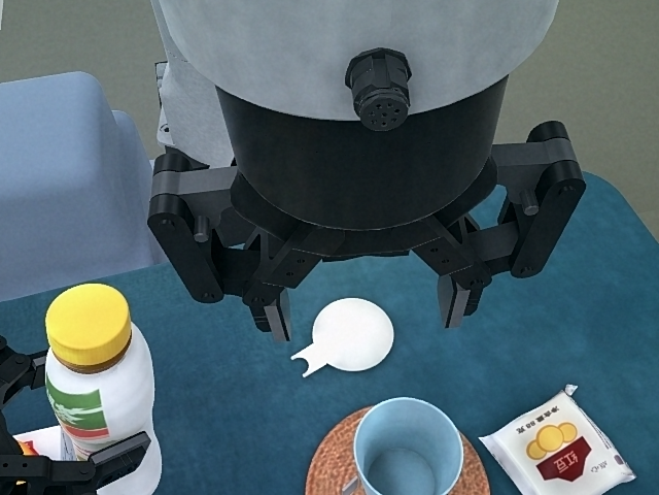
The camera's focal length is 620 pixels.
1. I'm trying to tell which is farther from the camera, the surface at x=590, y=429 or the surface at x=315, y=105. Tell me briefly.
Looks like the surface at x=590, y=429.
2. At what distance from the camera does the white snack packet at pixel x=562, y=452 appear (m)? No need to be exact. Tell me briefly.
Roughly 0.52 meters.
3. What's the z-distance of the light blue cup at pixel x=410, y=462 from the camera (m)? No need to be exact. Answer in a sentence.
The light blue cup at pixel x=410, y=462 sits about 0.54 meters away.
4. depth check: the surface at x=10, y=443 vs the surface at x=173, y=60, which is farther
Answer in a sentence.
My answer is the surface at x=173, y=60.
